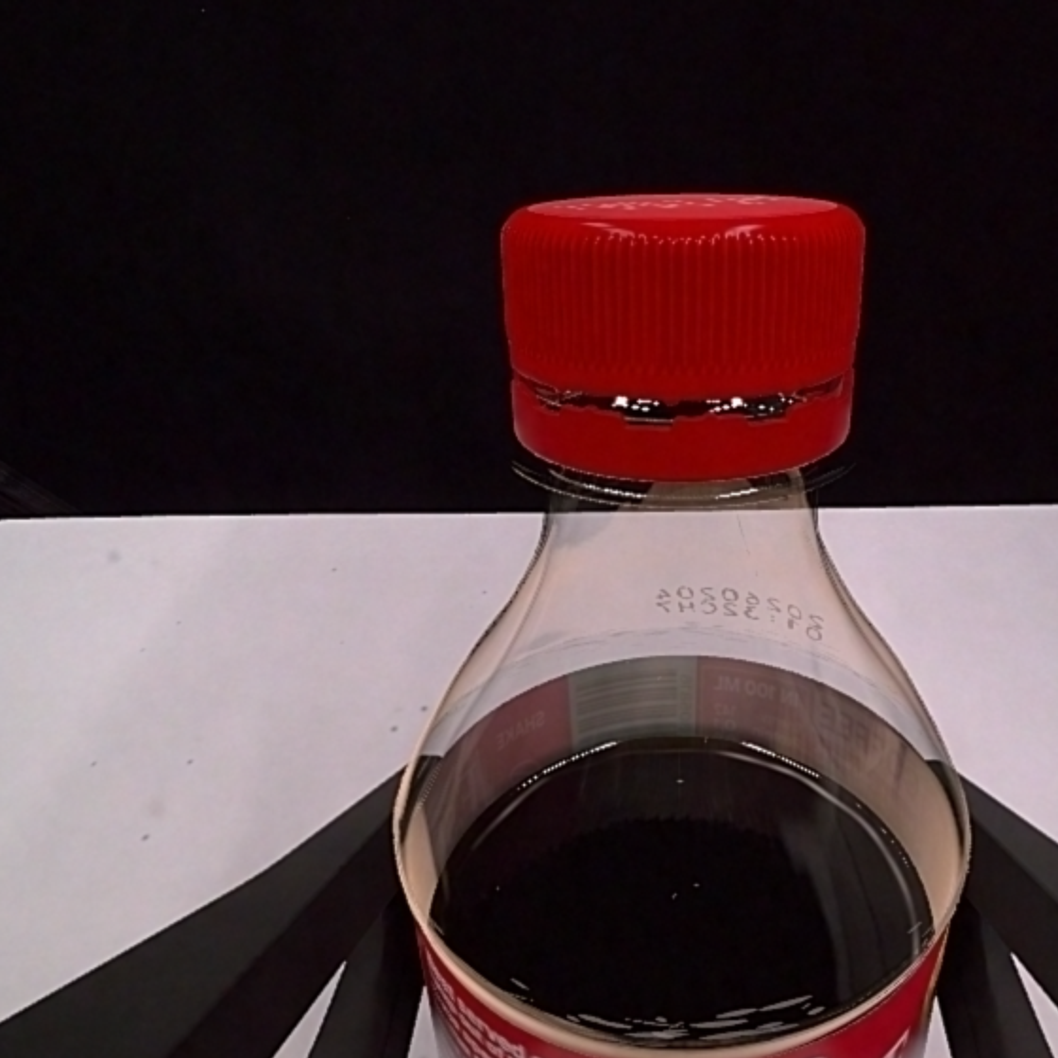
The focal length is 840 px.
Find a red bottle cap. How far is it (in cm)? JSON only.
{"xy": [645, 331], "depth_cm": 5.9}
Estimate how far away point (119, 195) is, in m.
0.99
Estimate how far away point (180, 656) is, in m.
0.26
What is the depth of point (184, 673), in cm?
25.7
